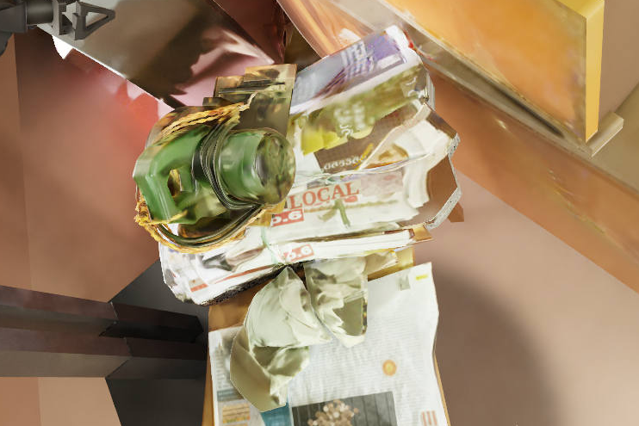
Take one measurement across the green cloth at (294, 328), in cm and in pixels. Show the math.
Physical span ≈ 34.0 cm
Edge pixels: (231, 381), (389, 250)
Span in the image = √((389 − 231)² + (381 − 250)²) = 205 px
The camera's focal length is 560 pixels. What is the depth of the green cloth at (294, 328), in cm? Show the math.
Depth = focal length × physical span / span in the image = 560 × 34.0 / 205 = 92.9 cm
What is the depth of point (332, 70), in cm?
104.2
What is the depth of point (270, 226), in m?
0.907
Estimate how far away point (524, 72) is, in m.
0.755
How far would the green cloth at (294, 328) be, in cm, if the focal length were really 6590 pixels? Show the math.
Depth = focal length × physical span / span in the image = 6590 × 34.0 / 205 = 1093.0 cm
